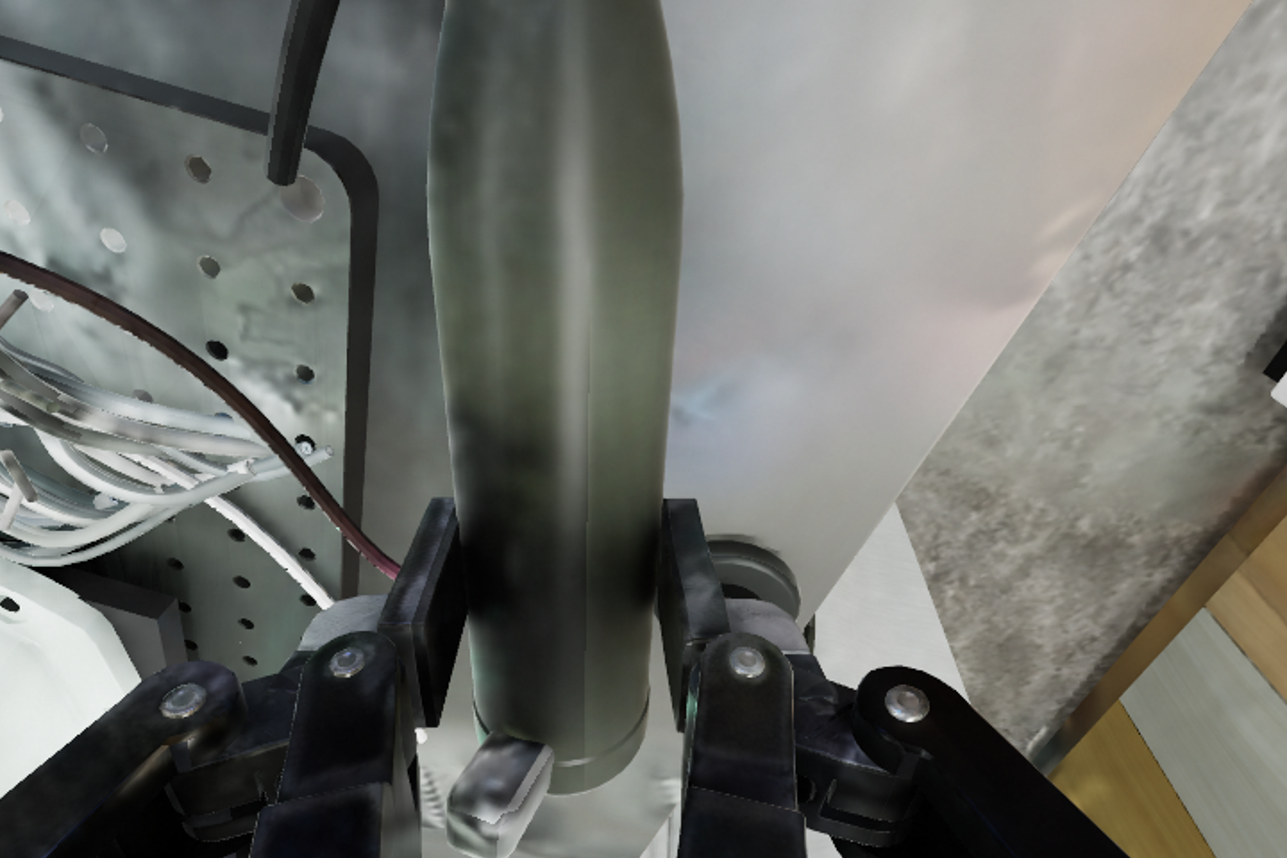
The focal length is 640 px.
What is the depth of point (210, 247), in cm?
16.5
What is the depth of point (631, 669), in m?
0.13
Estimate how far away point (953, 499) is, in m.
1.33
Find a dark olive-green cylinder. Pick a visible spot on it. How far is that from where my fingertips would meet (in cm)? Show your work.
Where the fingertips would meet: pixel (559, 541), depth ≈ 13.1 cm
Dark olive-green cylinder: pixel (597, 136), depth ≈ 7.7 cm
Forward = object depth - fingertip depth = 7.7 - 13.1 = -5.4 cm
Right of the fingertips ≈ 0.7 cm
Down from the fingertips ≈ -5.7 cm
Distance = √(forward² + right² + down²) = √((-5.4)² + 0.7² + (-5.7)²) = 7.9 cm
